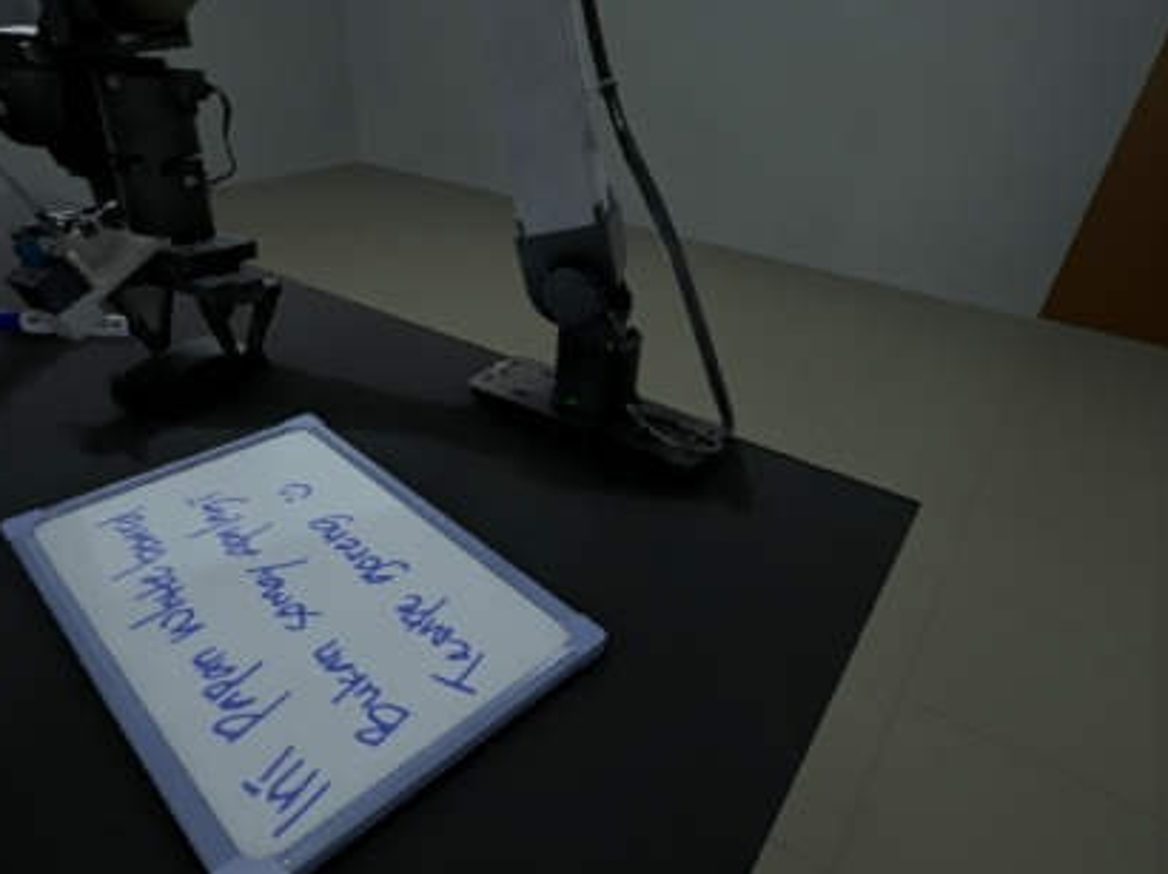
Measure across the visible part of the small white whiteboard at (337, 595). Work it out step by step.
Actual size ≈ 19.5 cm
Edges: (120, 725), (456, 524)
Size in pixels = sqrt((456 - 120)^2 + (725 - 524)^2) = 392 px
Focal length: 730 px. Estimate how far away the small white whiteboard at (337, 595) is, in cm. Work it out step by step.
Depth = focal length * actual size / size in pixels = 730 * 19.5 / 392 = 36.3 cm
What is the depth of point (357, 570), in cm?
40.7
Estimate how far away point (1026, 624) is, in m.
1.480
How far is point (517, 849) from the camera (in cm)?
29.1
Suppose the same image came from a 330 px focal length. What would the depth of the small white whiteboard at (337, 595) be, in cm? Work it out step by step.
Depth = focal length * actual size / size in pixels = 330 * 19.5 / 392 = 16.4 cm
